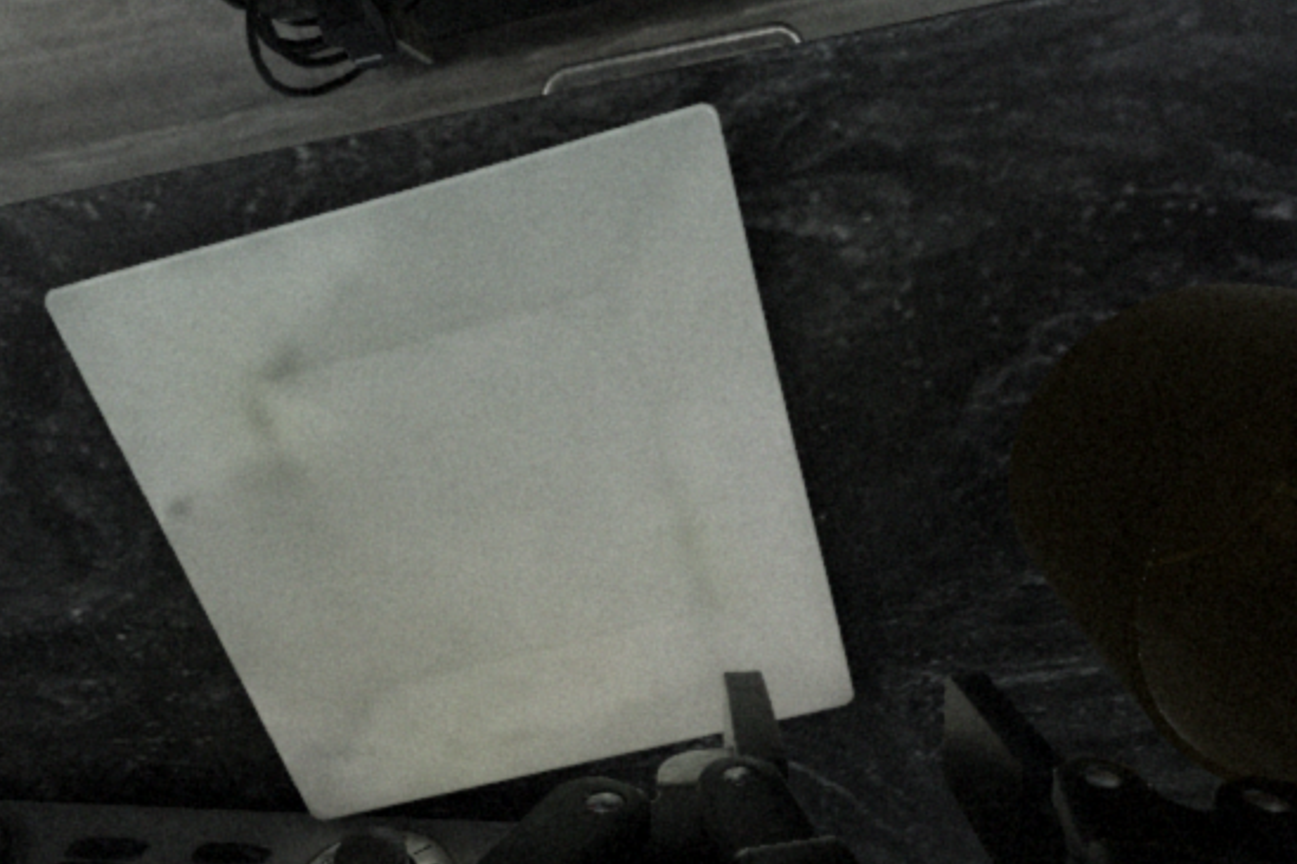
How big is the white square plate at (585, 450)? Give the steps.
Real span ≈ 18.3 cm
Edge pixels: (184, 572), (783, 401)
Span in pixels = sqrt((783 - 184)^2 + (572 - 401)^2) = 623 px
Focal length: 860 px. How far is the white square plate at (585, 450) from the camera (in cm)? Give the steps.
Distance from the camera = focal length * real span / span in pixels = 860 * 18.3 / 623 = 25.3 cm
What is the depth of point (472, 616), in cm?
27.2
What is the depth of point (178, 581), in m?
0.277
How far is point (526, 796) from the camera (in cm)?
30.8
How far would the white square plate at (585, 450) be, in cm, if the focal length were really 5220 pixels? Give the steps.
Distance from the camera = focal length * real span / span in pixels = 5220 * 18.3 / 623 = 153.3 cm
